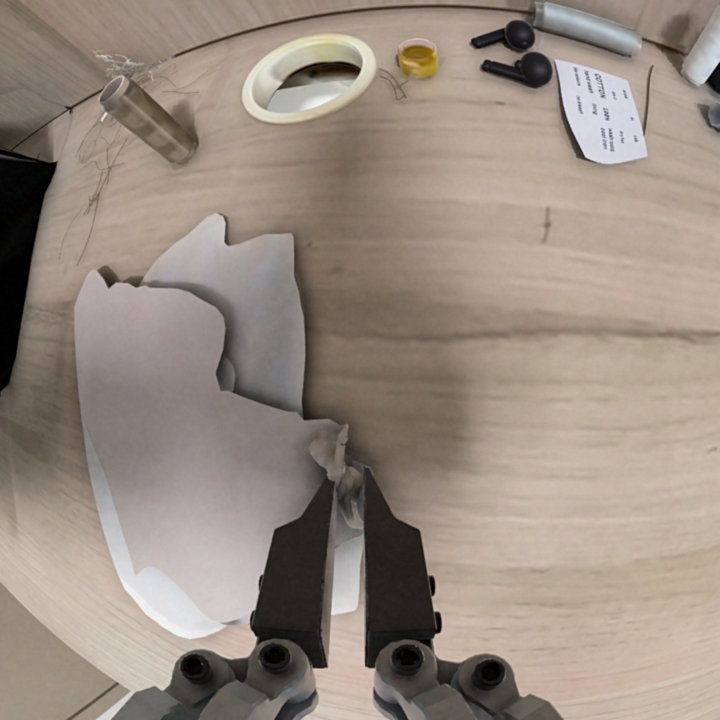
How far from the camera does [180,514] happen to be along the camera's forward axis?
12.9 cm

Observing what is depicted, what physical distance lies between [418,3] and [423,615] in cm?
26.9

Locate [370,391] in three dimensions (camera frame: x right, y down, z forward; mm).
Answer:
(4, 11, 132)

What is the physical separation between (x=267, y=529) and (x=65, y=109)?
38.2 centimetres

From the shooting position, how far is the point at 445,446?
0.12 meters

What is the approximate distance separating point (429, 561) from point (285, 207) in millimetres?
154

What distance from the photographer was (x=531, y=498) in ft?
0.38

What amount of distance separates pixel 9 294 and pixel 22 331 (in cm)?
2.9

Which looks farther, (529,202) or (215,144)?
(215,144)

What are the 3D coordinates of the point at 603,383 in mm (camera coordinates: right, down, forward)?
(90, 9, 114)

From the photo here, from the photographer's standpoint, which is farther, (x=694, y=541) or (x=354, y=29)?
(x=354, y=29)

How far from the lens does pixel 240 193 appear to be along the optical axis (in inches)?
5.89

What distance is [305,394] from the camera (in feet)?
0.45

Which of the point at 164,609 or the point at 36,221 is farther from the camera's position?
the point at 36,221

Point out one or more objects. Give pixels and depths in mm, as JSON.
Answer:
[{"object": "black earbud", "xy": [541, 69], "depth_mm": 112}, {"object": "amber yellow ring", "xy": [427, 69], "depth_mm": 131}, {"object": "silvery grey cylinder", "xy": [545, 18], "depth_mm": 114}, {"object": "khaki thread spool", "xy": [138, 103], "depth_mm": 110}, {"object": "cream ring", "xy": [338, 44], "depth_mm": 150}, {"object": "white label", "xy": [619, 139], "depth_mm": 115}]

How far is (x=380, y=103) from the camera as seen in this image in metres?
0.14

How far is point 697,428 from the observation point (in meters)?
0.10

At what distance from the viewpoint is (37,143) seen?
0.696ft
